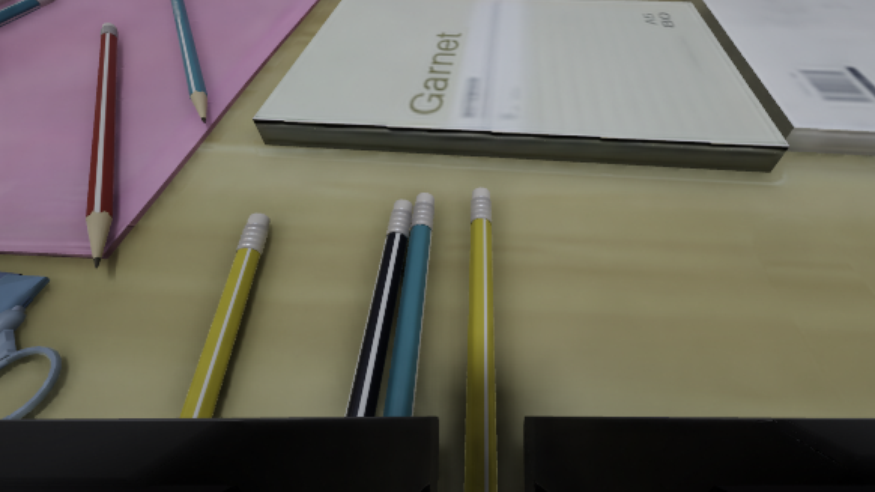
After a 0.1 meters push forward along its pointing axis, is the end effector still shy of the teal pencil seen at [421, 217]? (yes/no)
no
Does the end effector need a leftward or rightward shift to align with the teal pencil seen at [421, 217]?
left
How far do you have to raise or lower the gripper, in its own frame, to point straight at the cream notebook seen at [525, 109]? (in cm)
up by 10 centimeters
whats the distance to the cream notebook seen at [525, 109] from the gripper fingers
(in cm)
about 12 centimeters
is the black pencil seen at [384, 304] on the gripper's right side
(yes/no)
no
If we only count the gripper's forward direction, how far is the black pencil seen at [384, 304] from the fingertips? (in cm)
about 3 centimeters
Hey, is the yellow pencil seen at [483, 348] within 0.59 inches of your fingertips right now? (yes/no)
no
